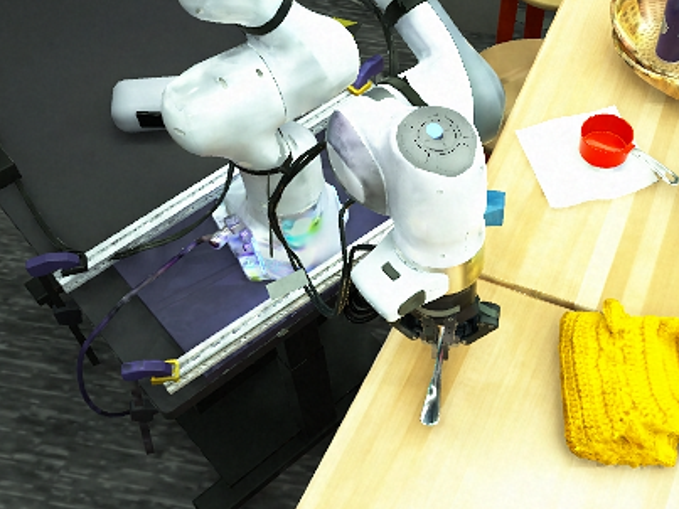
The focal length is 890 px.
Which of these is closer to the viewer: the yellow cloth @ column 607, row 366 or the white napkin @ column 556, row 157?
a. the yellow cloth
b. the white napkin
Answer: a
Which is at a greater distance from the camera, the spot at pixel column 374, row 376 or the spot at pixel column 201, row 381?
a. the spot at pixel column 201, row 381
b. the spot at pixel column 374, row 376
Answer: a
The spot at pixel column 27, row 376 — depth?
a. 7.4 feet
b. 3.9 feet
Answer: a
How far away does the spot at pixel column 447, row 331 sit from the point where this was shot?
a. 4.7 feet
b. 7.0 feet
c. 10.4 feet
d. 3.1 feet
Answer: d
If I'm looking through this camera, how far away is the spot at pixel column 182, row 459?
a. 6.8 feet
b. 10.8 feet
Answer: a
What is the distance between the camera and the spot at pixel column 106, row 368?
a. 7.4 feet
b. 1.8 feet
c. 3.7 feet
Answer: a
What distance separates the yellow cloth @ column 607, row 366 from the spot at pixel column 374, row 376?
a. 0.9 feet
b. 0.3 feet
c. 0.1 feet
d. 0.5 feet
Answer: a
Is the spot at pixel column 17, row 125 less than 2 feet away from where the picture was taken?
a. No
b. Yes
Answer: a
